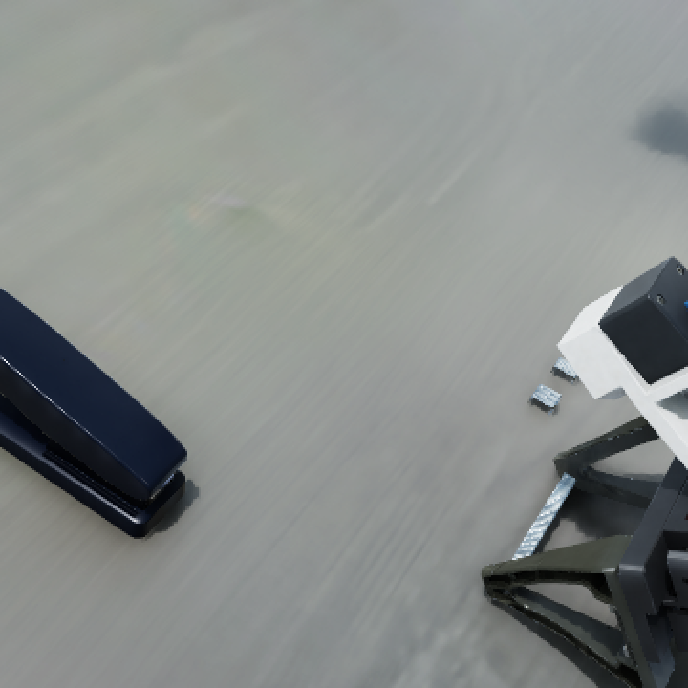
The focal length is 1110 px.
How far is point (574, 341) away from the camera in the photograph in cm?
39.8

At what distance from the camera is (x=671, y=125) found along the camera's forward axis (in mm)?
743

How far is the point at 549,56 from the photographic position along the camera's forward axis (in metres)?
0.77

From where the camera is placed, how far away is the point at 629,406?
1.815 ft

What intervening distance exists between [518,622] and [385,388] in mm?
128

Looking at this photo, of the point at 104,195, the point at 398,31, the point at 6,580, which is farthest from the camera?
the point at 398,31

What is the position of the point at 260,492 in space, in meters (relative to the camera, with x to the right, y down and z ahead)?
(-0.035, 0.063, 0.473)

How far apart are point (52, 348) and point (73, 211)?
0.15 m

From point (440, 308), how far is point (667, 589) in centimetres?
21.7

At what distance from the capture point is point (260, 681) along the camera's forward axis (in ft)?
1.36

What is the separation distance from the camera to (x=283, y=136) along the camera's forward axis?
2.125 feet

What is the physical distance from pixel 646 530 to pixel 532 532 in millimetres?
81

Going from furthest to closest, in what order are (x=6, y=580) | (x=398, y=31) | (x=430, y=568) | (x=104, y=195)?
1. (x=398, y=31)
2. (x=104, y=195)
3. (x=430, y=568)
4. (x=6, y=580)

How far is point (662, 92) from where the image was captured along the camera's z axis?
2.525ft

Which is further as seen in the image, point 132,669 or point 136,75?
point 136,75

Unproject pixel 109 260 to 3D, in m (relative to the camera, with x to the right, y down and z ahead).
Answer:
(-0.116, -0.041, 0.549)

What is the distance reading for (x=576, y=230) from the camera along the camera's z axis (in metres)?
0.64

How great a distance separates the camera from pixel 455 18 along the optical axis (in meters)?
0.78

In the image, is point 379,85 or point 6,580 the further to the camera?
point 379,85

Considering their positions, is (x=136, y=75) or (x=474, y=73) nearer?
(x=136, y=75)

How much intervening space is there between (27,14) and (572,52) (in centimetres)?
37.2

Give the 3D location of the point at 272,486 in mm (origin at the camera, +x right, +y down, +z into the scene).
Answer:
(-31, 61, 476)

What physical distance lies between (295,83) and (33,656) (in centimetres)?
40.4
